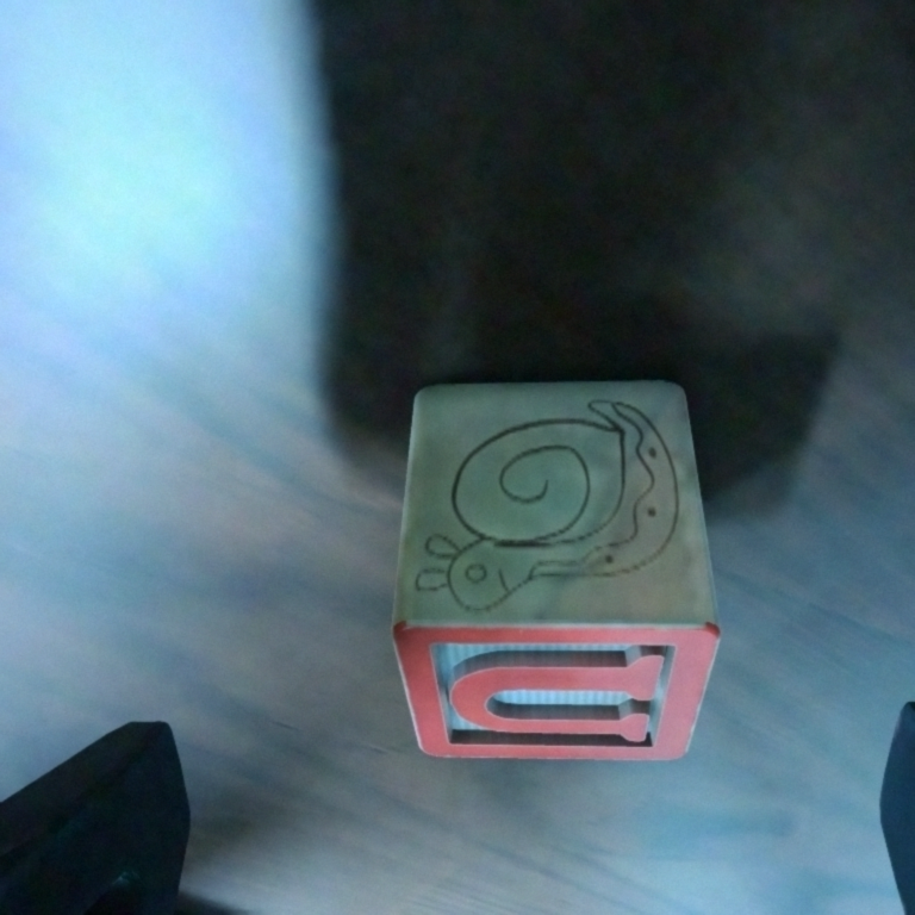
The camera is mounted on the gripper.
tip-to-point at column 92, row 1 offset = left: 3.5 centimeters; up: 7.0 centimeters; forward: 0.8 centimeters
tip-to-point at column 579, row 73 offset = right: 0.3 centimeters; up: 6.5 centimeters; forward: 0.9 centimeters
tip-to-point at column 597, row 446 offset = right: 0.7 centimeters; up: 2.9 centimeters; forward: 1.4 centimeters
